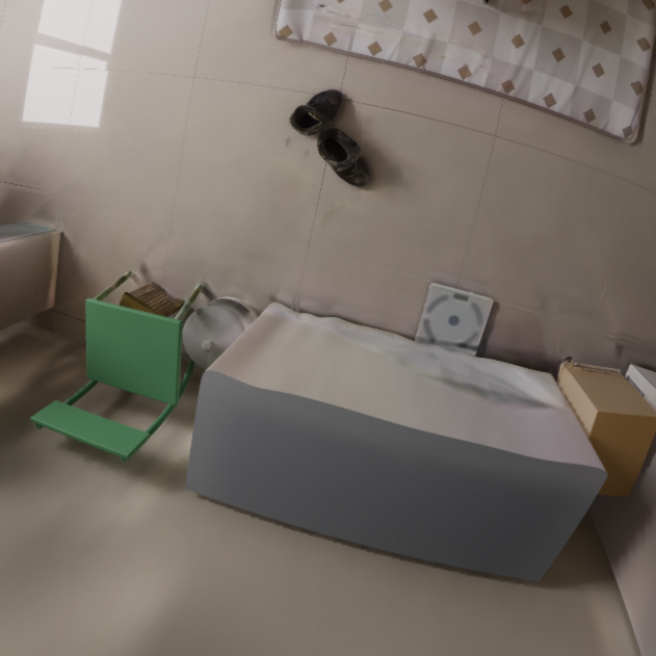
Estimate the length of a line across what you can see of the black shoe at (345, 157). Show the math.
Physical span ≈ 25.0 cm
Endpoints: (323, 131), (367, 182)
Span in pixels = √((367 - 323)² + (182 - 131)²) = 67 px
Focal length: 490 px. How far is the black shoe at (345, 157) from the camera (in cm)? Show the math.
Distance = focal length × physical span / span in pixels = 490 × 25.0 / 67 = 182.8 cm
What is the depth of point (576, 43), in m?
1.379
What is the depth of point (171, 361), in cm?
169.9
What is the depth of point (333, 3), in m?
1.599
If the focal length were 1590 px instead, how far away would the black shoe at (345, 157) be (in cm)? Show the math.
Distance = focal length × physical span / span in pixels = 1590 × 25.0 / 67 = 593.3 cm
